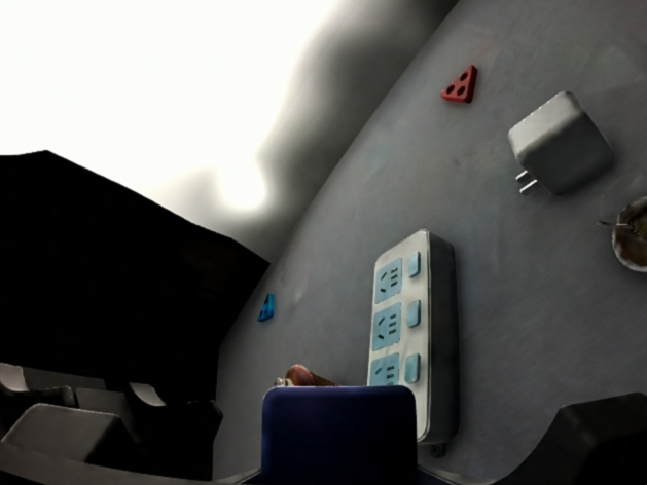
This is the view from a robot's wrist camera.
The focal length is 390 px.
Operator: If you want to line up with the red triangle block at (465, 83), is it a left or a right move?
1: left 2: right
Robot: 2
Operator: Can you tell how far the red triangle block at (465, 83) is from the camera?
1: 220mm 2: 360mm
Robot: 2
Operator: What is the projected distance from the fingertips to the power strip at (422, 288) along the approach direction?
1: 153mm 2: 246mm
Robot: 1
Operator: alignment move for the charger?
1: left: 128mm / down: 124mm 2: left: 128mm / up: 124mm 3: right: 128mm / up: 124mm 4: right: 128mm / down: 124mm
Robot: 3
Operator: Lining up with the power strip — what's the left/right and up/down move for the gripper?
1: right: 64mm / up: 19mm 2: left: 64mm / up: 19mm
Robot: 1
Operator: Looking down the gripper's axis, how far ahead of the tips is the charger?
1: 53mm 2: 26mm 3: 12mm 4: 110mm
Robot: 4
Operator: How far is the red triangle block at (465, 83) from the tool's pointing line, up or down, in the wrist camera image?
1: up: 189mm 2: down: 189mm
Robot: 1
